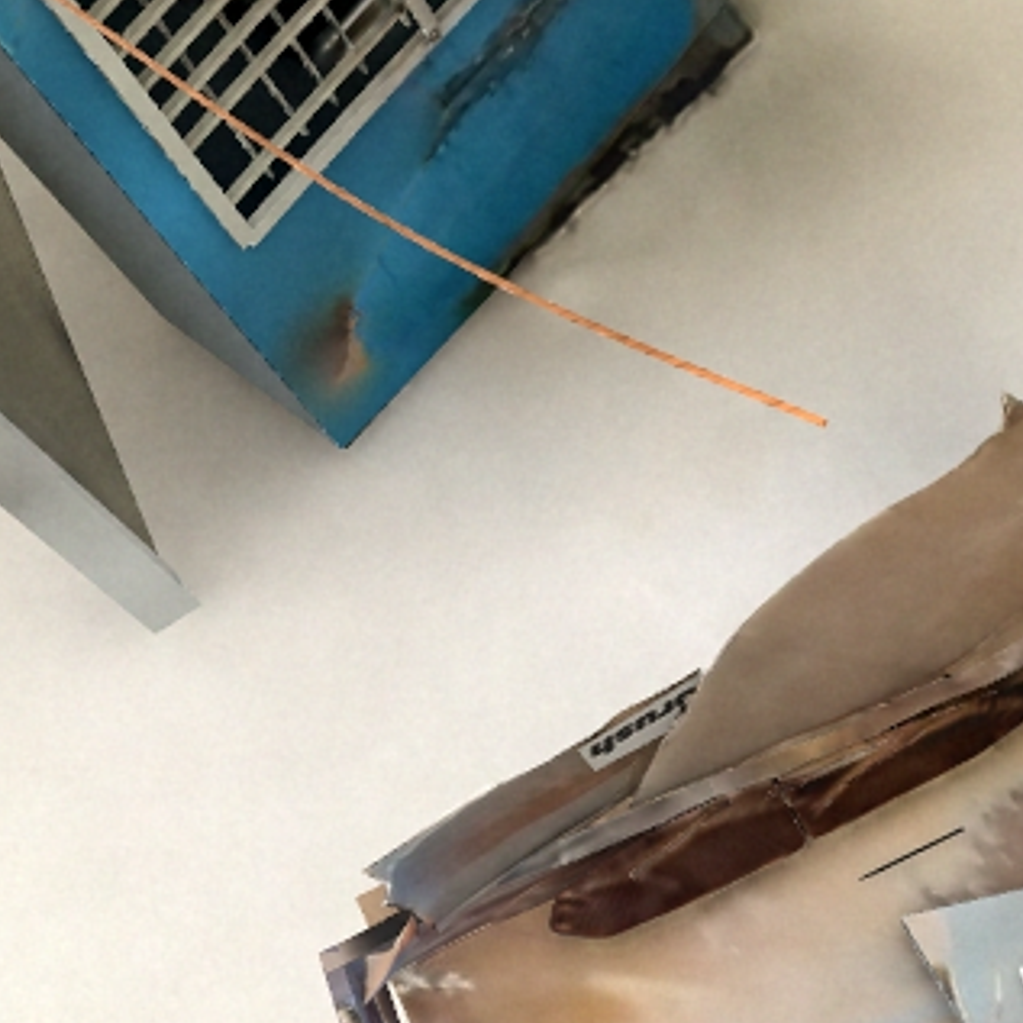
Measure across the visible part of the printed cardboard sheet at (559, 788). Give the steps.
Physical size ~ 21.6 cm
Edges: (393, 906), (690, 696)
Apparent size = sqrt((690 - 393)**2 + (906 - 696)**2) = 364 px
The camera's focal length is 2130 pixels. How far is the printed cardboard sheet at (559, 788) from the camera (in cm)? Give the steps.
Depth = focal length * physical size / apparent size = 2130 * 21.6 / 364 = 126.4 cm
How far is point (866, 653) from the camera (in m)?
1.257
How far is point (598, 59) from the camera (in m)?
2.352
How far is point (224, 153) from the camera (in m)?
2.150
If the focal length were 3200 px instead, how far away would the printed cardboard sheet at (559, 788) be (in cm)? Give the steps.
Depth = focal length * physical size / apparent size = 3200 * 21.6 / 364 = 189.9 cm
